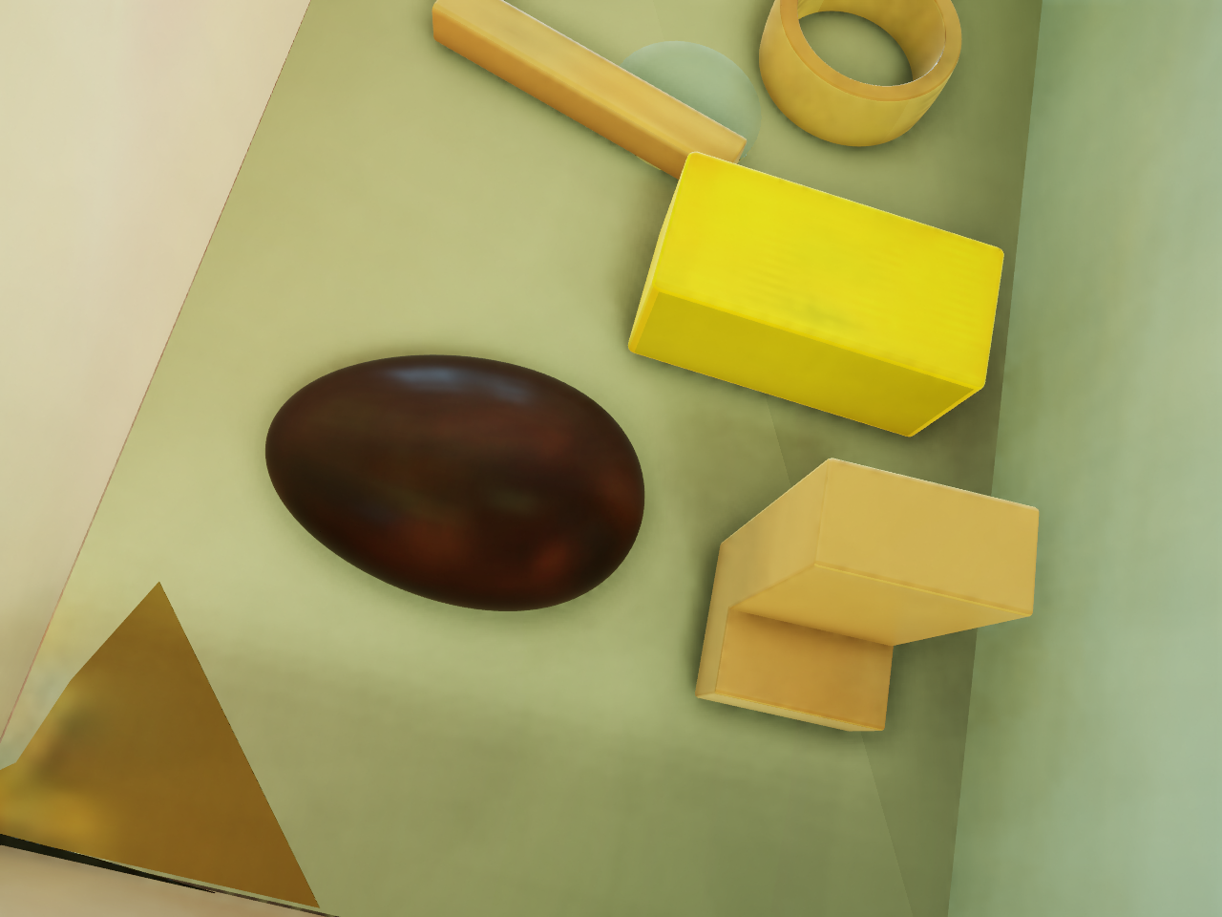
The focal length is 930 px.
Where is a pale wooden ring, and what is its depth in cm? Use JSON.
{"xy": [857, 117], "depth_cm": 19.4}
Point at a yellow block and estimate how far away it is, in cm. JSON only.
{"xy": [881, 332], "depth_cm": 15.9}
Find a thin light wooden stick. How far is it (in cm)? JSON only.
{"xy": [621, 117], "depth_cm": 18.7}
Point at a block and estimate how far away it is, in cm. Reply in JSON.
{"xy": [847, 589], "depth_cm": 12.4}
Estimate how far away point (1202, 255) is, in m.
0.139
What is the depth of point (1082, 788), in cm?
13.5
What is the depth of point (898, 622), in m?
0.137
